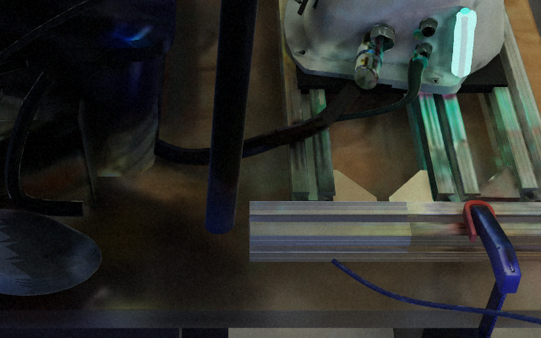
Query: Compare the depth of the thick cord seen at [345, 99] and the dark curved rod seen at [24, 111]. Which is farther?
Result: Between the thick cord seen at [345, 99] and the dark curved rod seen at [24, 111], the object deeper in the scene is the thick cord.
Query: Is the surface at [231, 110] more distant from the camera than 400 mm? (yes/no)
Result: Yes.
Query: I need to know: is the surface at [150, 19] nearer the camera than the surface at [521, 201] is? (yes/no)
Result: Yes.
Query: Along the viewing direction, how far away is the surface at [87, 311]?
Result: Relative to the camera, the surface at [87, 311] sits at a depth of 816 mm.
